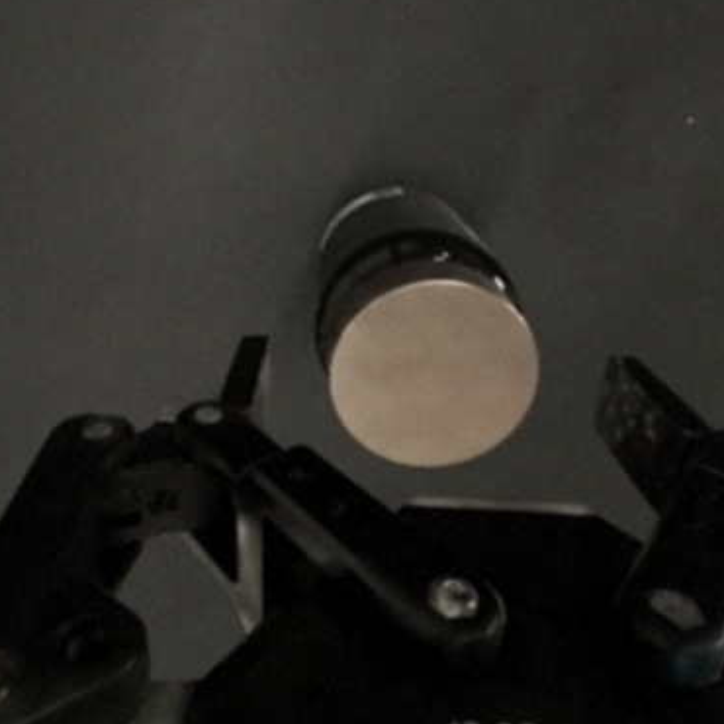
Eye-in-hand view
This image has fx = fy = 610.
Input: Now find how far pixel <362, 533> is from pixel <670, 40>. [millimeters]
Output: 242 millimetres.
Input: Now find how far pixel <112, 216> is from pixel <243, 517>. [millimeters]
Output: 198 millimetres.
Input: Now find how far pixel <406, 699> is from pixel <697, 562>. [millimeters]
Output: 41 millimetres.
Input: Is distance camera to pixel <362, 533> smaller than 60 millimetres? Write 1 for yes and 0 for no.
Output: 0
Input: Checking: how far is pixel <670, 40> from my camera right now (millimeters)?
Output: 233 millimetres.
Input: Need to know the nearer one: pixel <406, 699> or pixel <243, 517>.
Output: Pixel <406, 699>.
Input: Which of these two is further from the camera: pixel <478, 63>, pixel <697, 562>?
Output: Pixel <478, 63>.
